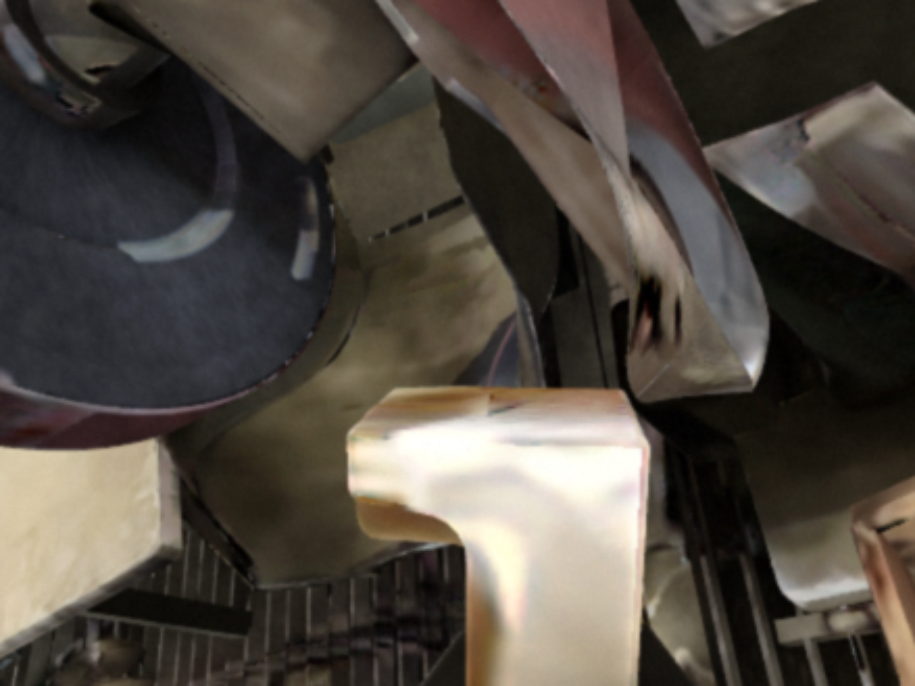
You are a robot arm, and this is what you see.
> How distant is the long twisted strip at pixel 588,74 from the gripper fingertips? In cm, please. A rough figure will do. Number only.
14
